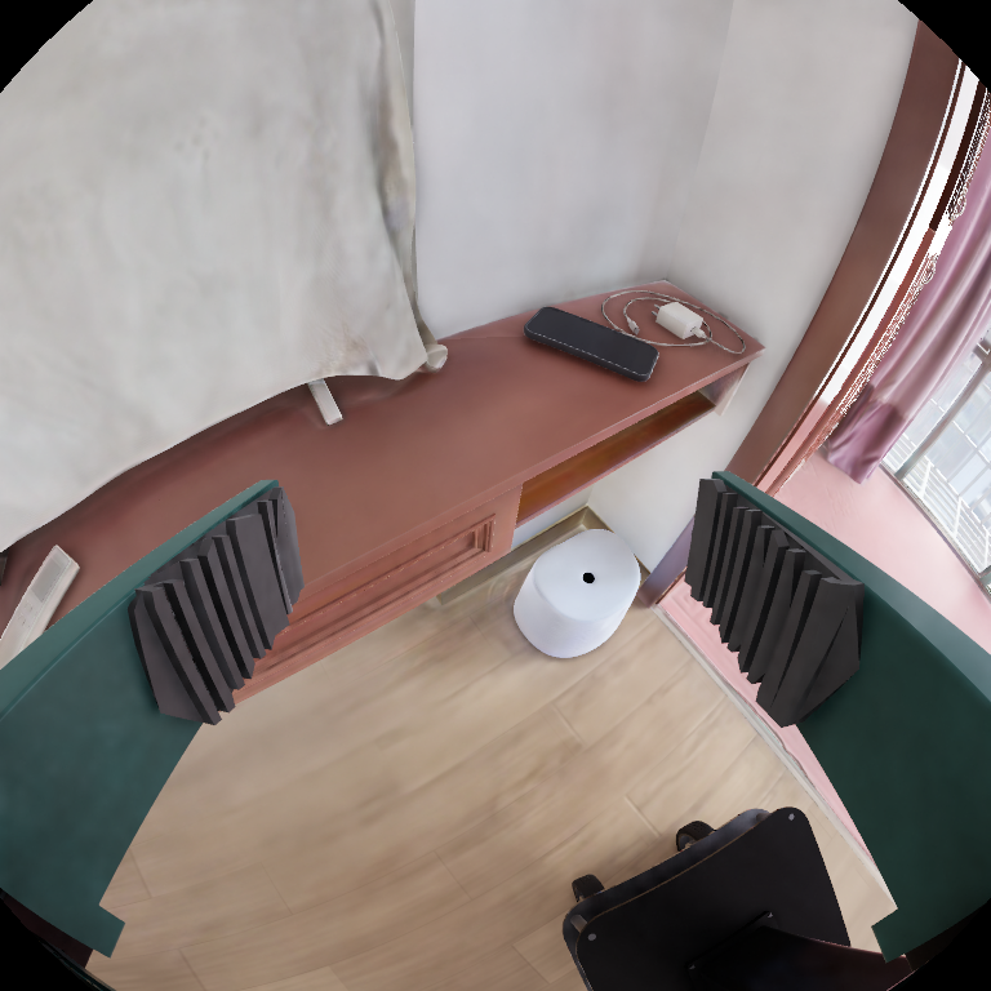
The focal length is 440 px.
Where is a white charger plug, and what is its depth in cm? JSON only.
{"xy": [683, 321], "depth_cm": 54.8}
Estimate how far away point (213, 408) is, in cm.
36.4
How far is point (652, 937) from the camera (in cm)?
39.7
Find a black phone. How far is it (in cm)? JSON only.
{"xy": [563, 334], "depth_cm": 51.7}
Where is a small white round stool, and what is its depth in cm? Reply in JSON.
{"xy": [573, 622], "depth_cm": 89.7}
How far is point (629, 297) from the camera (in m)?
0.630
